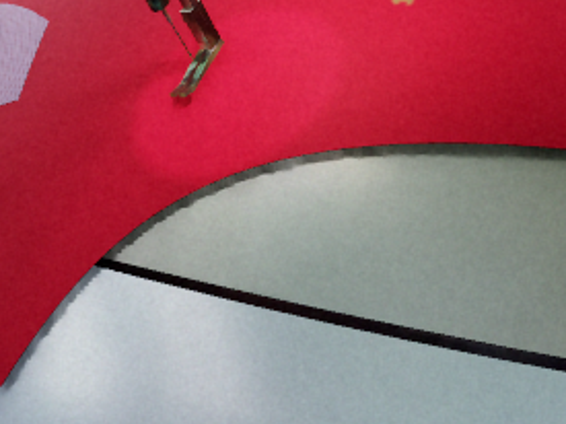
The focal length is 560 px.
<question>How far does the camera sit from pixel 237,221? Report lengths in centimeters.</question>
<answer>The depth is 20.6 centimeters.</answer>
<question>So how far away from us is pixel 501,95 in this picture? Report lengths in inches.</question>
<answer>That's 7.5 inches.</answer>
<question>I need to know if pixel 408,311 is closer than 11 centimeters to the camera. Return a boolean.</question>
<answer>false</answer>
